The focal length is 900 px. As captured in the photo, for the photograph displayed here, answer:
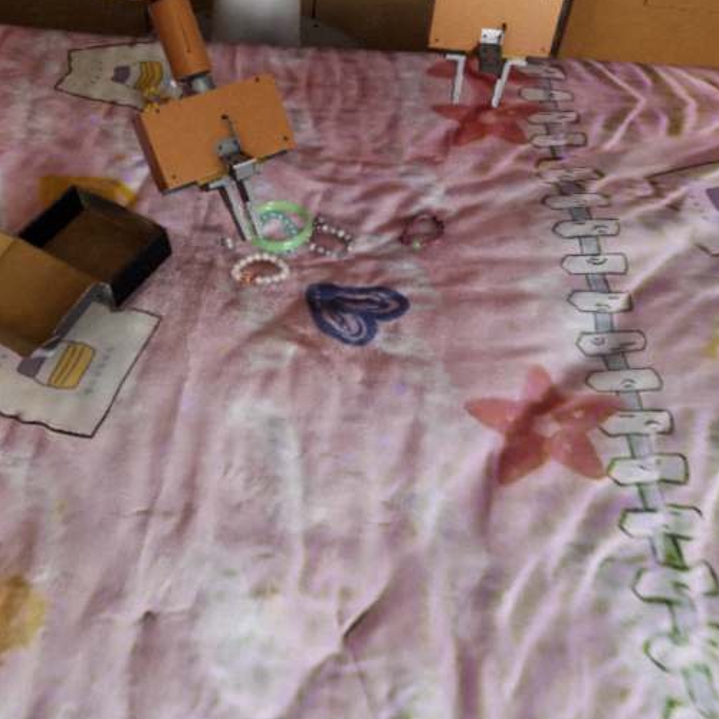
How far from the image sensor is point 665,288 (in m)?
1.123

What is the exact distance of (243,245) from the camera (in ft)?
3.748

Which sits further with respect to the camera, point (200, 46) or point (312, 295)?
point (312, 295)

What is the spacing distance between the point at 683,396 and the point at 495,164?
45.0 centimetres

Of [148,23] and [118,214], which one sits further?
[148,23]

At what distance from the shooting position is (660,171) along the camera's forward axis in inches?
49.93

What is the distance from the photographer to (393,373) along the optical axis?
995 mm

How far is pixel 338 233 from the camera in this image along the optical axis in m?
1.157

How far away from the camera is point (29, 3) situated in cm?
213.6

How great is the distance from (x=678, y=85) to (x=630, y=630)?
3.202ft

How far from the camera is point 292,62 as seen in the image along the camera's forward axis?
142.9 cm

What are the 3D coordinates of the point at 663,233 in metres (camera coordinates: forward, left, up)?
(1.180, -0.398, 0.165)

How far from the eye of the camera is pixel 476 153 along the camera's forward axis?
129.0cm

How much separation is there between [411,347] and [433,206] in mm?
270

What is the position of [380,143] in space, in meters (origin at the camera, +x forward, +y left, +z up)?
(1.292, -0.030, 0.311)

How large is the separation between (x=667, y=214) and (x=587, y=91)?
318 millimetres

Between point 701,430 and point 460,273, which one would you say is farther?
point 460,273
